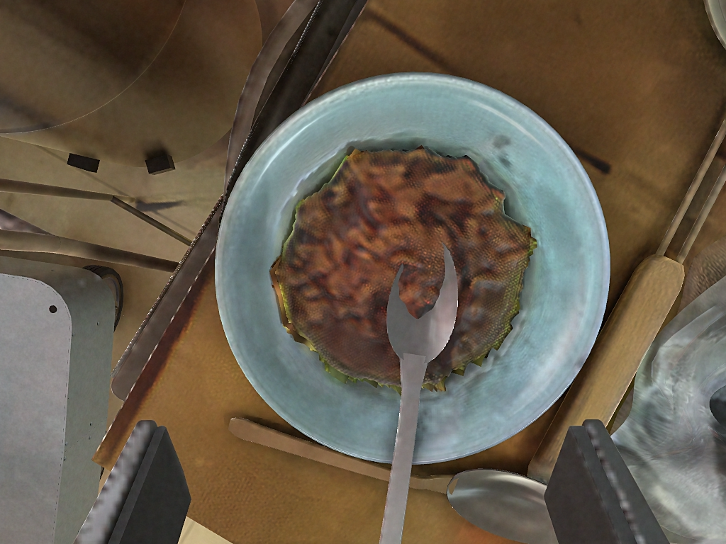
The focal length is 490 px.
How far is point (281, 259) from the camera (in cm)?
25.0
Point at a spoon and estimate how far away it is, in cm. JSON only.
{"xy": [417, 350], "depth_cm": 24.4}
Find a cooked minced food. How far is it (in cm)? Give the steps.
Pixel: (347, 285)
Edges: (318, 353), (493, 184)
Size in pixels = sqrt((493 - 318)^2 + (353 - 184)^2) = 243 px
True size: about 12.4 cm
Distance = focal length * true size / size in pixels = 490 * 12.4 / 243 = 25.0 cm
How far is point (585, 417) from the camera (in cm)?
27.2
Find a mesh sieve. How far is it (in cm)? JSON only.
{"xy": [599, 370], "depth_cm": 26.8}
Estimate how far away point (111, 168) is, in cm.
108.1
